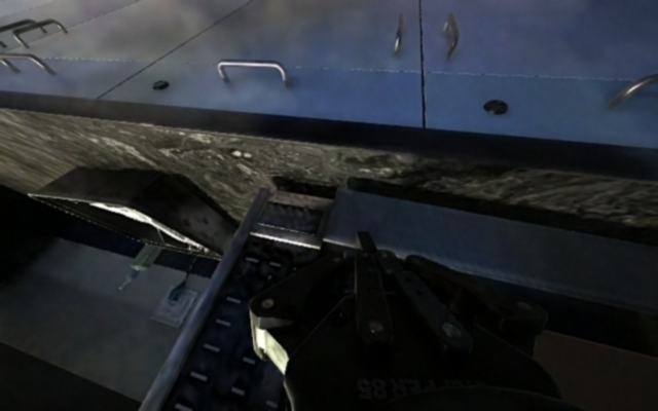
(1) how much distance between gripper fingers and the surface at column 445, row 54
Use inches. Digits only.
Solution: 14
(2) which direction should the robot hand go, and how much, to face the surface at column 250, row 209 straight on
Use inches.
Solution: left: 5 / up: 0
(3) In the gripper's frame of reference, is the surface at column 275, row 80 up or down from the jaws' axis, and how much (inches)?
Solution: up: 7
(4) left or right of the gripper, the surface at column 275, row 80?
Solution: left
